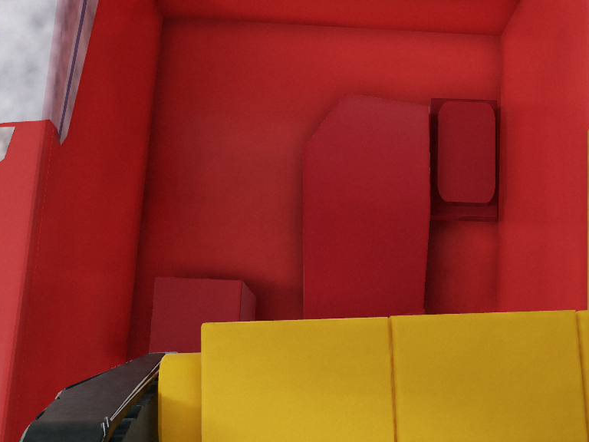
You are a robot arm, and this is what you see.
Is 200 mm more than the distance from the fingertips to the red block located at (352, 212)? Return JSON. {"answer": true}
